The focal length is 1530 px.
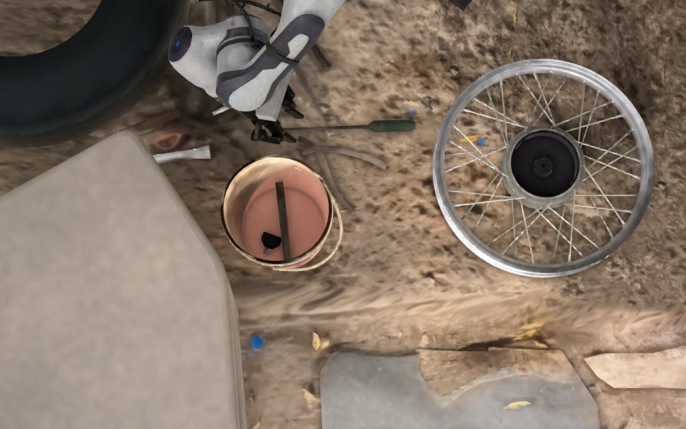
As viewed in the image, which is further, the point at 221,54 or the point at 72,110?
the point at 72,110

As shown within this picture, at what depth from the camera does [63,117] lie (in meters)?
2.900

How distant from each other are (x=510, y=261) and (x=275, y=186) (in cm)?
48.3

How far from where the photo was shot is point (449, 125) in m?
3.048

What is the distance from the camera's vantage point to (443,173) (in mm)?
3030

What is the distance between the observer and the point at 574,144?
302.7cm

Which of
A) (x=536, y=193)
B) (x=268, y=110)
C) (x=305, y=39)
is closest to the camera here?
(x=305, y=39)

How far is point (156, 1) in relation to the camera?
2.927 metres

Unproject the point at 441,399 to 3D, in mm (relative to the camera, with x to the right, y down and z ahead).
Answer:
(200, 376, 3111)

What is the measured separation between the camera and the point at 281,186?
3.000 metres

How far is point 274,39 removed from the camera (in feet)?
8.474

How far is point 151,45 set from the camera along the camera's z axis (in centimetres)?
291.7

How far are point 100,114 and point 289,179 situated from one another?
389 millimetres

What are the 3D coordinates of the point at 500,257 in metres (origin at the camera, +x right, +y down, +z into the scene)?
(0.309, 0.085, 2.985)

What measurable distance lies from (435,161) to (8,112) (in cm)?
83.1

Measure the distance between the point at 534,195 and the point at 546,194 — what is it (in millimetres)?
40

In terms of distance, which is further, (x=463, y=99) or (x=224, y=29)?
(x=463, y=99)
